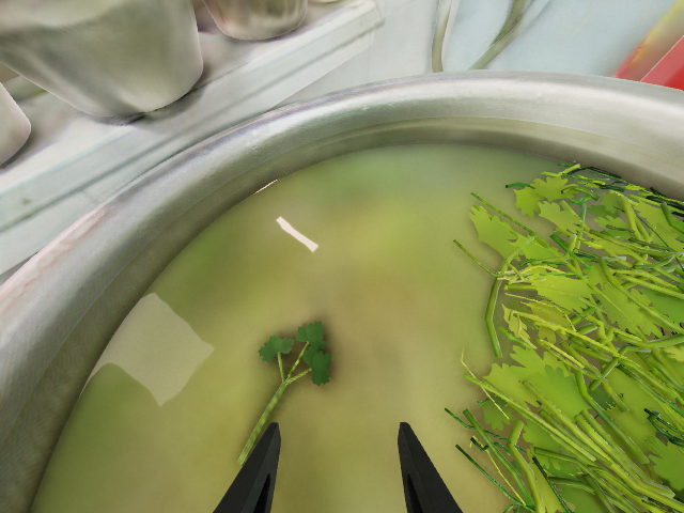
which one closer to camera, the coriander sprig at pixel x=271, y=350 or the floating green coriander at pixel x=674, y=229? the coriander sprig
How far back from the lens is the coriander handful at pixel x=638, y=312? Give it in cm. 16.7 centimetres
Where along the depth axis is point x=529, y=348, counting from the camera? Give it in cm. 16.0 centimetres
